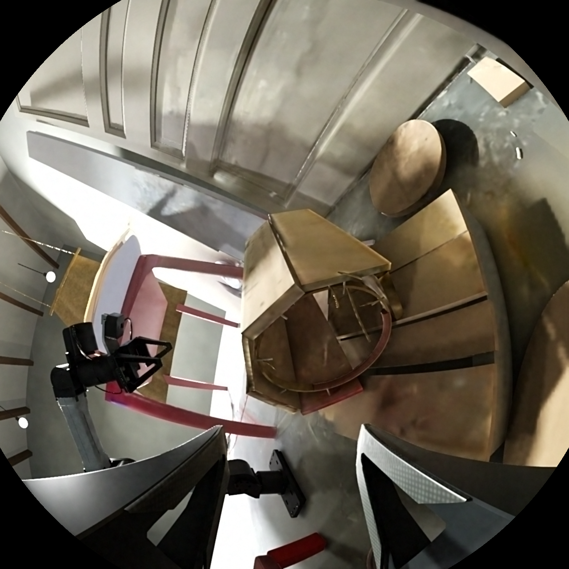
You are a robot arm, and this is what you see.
the large round wooden disc at [397, 163] vs the red chair at [146, 293], which is further away the red chair
Could you estimate how far the slatted wooden container at [305, 363] is from the camera? Roughly is fine. Spell it out. twenty-six centimetres
Depth reading at the spot at pixel [290, 304]? Roughly is fine. Spell it out. fourteen centimetres
Is the spot at pixel [470, 376] farther from the camera than the spot at pixel [439, 303]? True or false? false
Depth estimate for the spot at pixel [437, 395], please. Roughly is fine. Spell it out. thirteen centimetres
